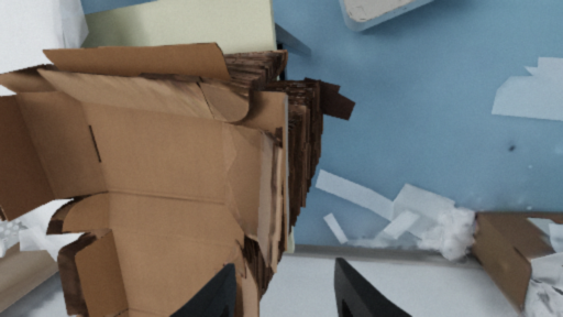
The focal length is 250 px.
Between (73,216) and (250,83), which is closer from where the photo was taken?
(250,83)

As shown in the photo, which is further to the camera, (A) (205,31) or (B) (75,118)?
(A) (205,31)

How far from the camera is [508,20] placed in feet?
2.794

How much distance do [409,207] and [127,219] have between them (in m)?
1.144

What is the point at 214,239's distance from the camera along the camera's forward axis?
231mm

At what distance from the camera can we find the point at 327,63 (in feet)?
3.304

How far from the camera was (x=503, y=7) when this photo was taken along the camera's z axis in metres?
0.843

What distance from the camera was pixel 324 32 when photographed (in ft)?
3.193

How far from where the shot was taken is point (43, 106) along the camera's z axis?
0.703ft

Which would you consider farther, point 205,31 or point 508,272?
point 508,272

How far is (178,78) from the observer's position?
185 millimetres

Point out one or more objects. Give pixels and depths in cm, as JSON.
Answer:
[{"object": "brown box blank", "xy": [53, 148], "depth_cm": 22.6}, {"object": "white scrap paper", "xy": [534, 96], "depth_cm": 90.3}]

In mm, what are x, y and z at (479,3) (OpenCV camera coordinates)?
(670, -522, 853)

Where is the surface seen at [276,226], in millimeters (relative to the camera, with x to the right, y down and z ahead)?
(-3, 46, 171)

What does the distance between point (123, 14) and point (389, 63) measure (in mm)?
893

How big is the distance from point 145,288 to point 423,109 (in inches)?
41.77

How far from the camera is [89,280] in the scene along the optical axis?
0.254m

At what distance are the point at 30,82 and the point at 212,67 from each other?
170mm
